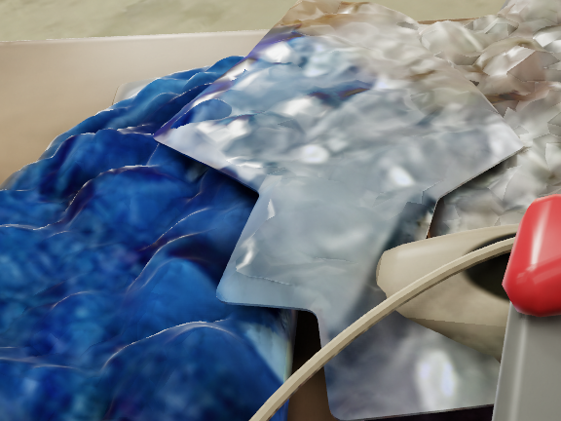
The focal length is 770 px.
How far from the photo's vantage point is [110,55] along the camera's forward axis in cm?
33.6

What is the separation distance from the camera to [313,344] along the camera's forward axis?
204mm

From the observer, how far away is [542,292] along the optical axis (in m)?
0.116

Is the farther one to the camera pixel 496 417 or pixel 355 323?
pixel 355 323

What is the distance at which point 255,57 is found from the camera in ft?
0.863

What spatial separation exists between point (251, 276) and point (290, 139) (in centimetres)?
5.8

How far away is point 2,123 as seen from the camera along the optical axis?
31.1cm

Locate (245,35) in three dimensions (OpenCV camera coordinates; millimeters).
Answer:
(-15, -74, 327)

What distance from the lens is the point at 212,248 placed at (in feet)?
0.662

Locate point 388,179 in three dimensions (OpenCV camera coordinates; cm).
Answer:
(2.9, -0.8, 20.8)

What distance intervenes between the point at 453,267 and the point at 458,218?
1.71 inches

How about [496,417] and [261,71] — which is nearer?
[496,417]

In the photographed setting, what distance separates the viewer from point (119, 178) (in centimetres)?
22.3

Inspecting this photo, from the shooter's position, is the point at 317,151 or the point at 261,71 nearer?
the point at 317,151

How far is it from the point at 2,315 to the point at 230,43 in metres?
0.166

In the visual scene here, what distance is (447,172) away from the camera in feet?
0.686

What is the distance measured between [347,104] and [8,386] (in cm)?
12.2
